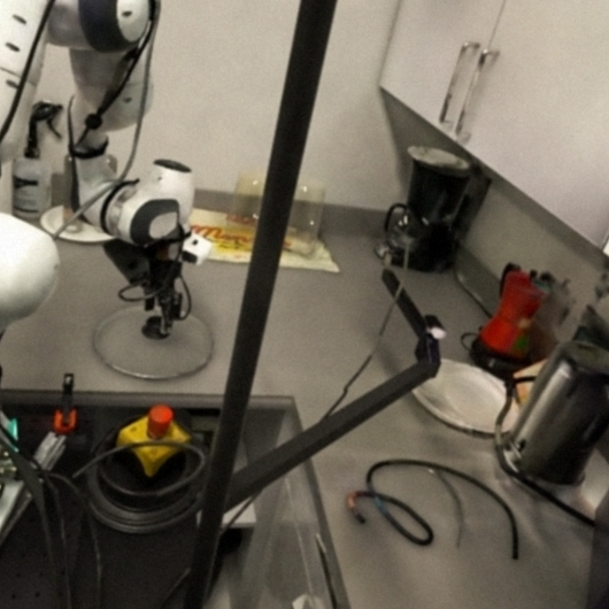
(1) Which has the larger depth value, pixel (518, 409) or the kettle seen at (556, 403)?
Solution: Of pixel (518, 409) and the kettle seen at (556, 403), the more remote from the camera is pixel (518, 409).
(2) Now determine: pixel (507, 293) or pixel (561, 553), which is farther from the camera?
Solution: Given pixel (507, 293) and pixel (561, 553), the farther one from the lens is pixel (507, 293).
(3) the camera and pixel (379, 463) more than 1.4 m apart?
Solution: nope
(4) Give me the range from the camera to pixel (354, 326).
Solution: The camera is separated from pixel (354, 326) by 1.44 m.
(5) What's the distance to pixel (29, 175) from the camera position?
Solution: Pixel (29, 175) is at a depth of 1.47 m.
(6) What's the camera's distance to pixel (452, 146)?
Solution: Pixel (452, 146) appears at a camera distance of 1.81 m.
